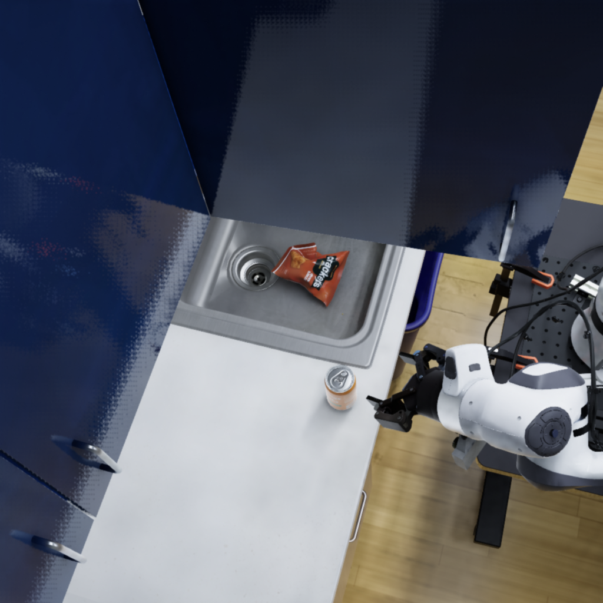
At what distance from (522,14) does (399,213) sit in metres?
0.377

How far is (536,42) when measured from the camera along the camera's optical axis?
790 mm

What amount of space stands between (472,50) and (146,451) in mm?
1111

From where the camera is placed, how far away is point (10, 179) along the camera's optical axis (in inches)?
27.77

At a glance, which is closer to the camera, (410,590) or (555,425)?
(555,425)

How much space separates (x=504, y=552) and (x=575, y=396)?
4.308 ft

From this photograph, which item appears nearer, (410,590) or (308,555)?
(308,555)

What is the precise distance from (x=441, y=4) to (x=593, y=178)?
2246 mm

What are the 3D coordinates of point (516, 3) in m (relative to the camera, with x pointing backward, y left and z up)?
(-0.754, -0.185, 0.257)

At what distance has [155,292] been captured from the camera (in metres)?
1.079

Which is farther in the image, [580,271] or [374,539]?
[374,539]

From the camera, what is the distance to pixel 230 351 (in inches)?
69.28

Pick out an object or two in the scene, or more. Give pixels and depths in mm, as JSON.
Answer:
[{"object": "orange soda can", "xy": [341, 390], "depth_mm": 1601}, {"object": "red snack bag", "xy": [299, 267], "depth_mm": 1907}]

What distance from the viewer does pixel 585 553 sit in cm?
235.7

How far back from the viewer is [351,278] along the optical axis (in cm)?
194.9

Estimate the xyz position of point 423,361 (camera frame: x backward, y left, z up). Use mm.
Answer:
(-1397, -195, -96)

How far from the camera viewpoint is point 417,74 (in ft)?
2.836

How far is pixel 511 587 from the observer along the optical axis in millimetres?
2334
